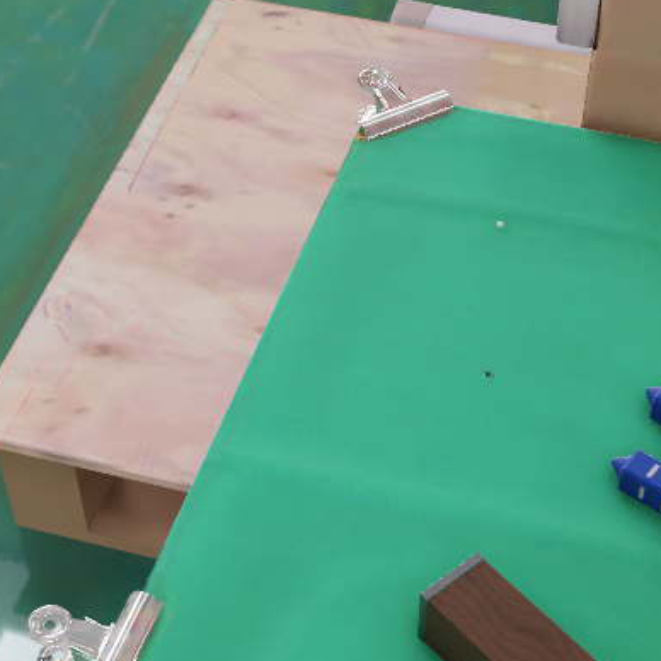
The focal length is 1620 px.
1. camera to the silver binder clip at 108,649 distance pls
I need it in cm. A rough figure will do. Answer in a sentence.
From where the picture was taken, the silver binder clip at 108,649 is about 89cm away.
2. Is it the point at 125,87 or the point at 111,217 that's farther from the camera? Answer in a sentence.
Ranking the point at 125,87 and the point at 111,217 by depth, the farther comes out as the point at 125,87.
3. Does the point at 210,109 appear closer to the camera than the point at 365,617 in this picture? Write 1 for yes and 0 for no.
0
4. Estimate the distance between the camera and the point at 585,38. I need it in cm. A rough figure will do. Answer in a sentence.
Relative to the camera, the point at 585,38 sits at a depth of 231cm.
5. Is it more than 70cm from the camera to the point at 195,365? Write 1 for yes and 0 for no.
1
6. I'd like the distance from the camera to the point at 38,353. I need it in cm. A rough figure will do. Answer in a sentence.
From where the picture was taken, the point at 38,353 is about 175cm away.
